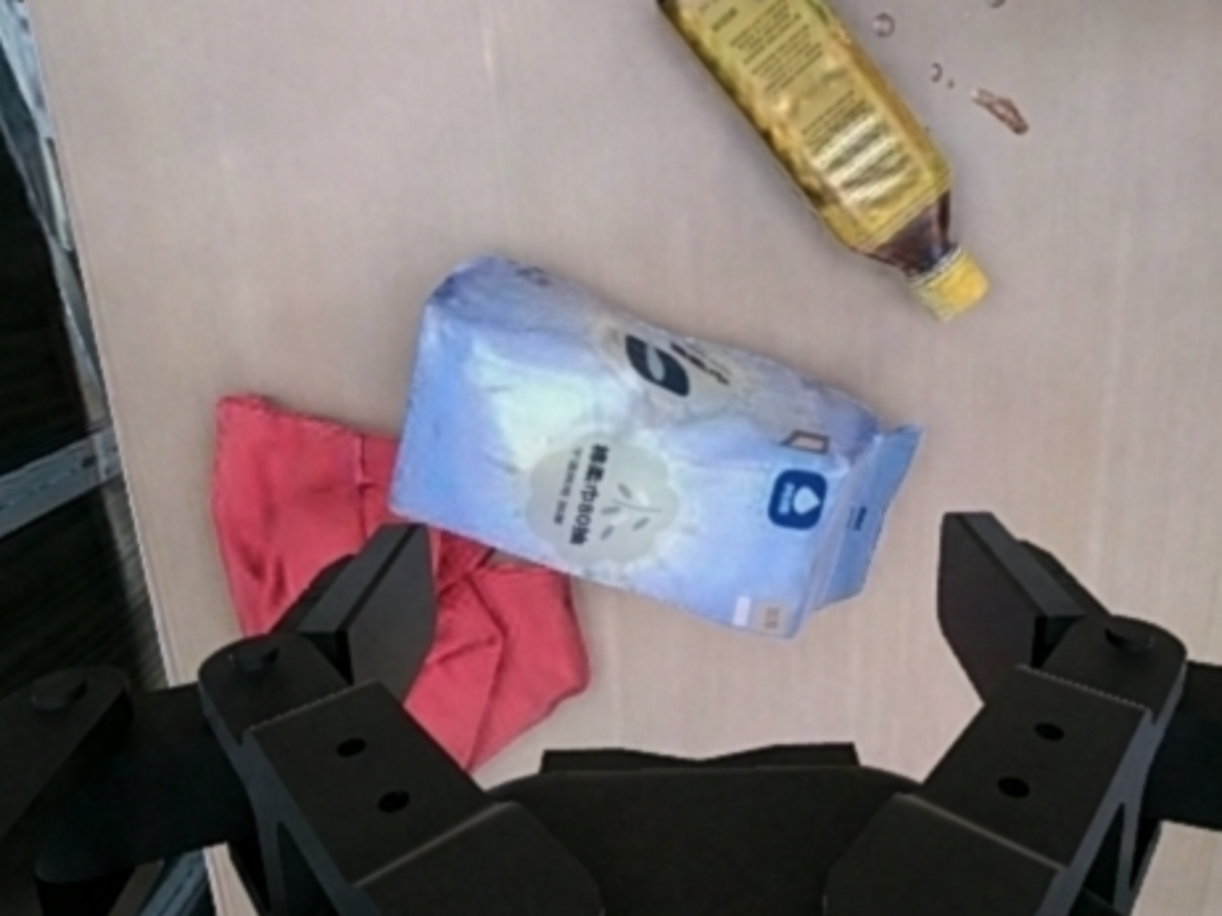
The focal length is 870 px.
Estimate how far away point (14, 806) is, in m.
0.077
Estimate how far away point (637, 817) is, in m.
0.076
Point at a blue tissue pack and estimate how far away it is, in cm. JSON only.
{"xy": [552, 392], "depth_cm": 39.0}
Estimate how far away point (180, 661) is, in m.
0.513
